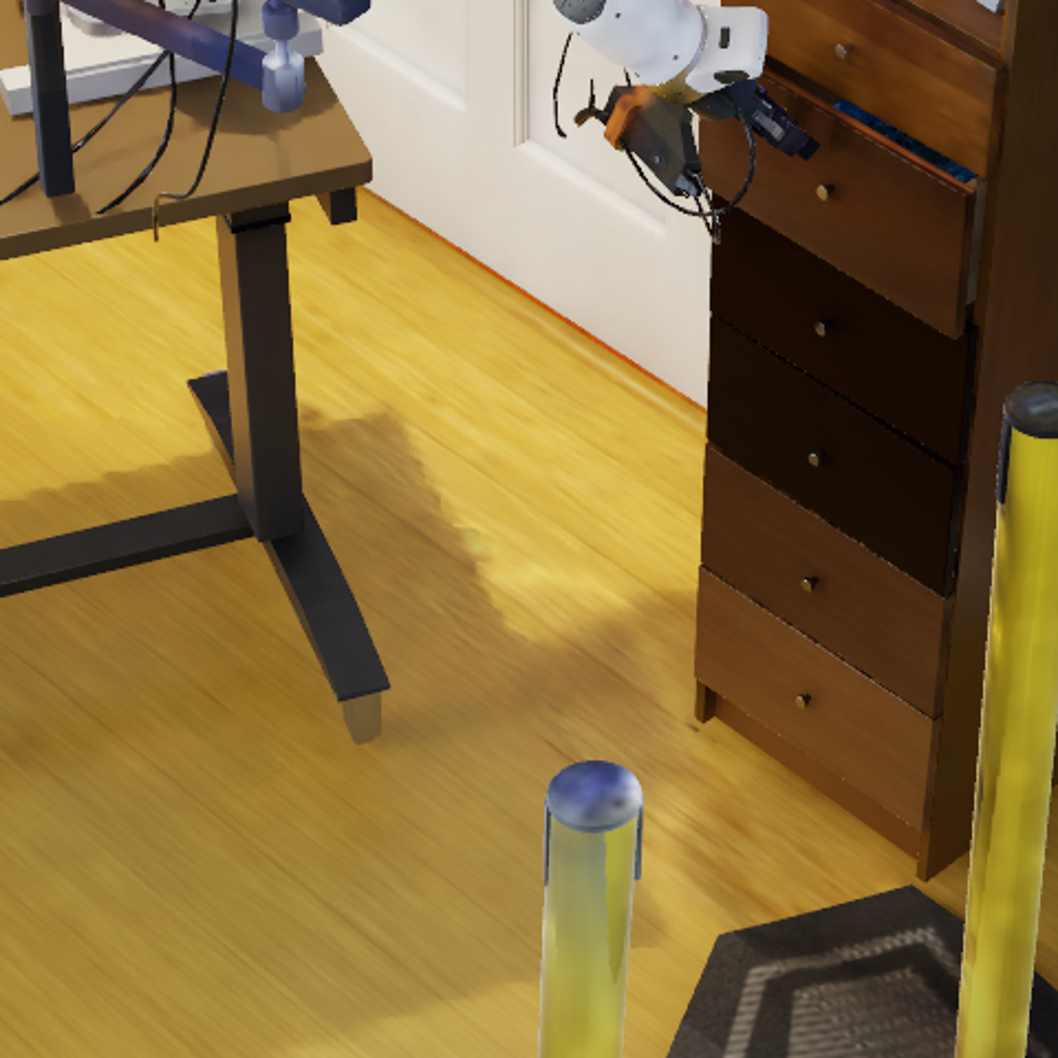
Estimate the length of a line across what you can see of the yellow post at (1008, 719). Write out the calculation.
Actual size ≈ 6.8 cm
Edge pixels: (981, 717), (1055, 724)
Apparent size = √((1055 - 981)² + (724 - 717)²) = 74 px
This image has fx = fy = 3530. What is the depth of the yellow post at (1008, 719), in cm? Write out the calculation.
Depth = focal length · actual size / apparent size = 3530 · 6.8 / 74 = 324.4 cm
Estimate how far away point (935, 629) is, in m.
3.72
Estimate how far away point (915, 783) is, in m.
3.88
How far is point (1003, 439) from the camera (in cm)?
302.3
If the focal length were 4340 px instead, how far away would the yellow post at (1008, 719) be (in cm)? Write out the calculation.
Depth = focal length · actual size / apparent size = 4340 · 6.8 / 74 = 398.8 cm
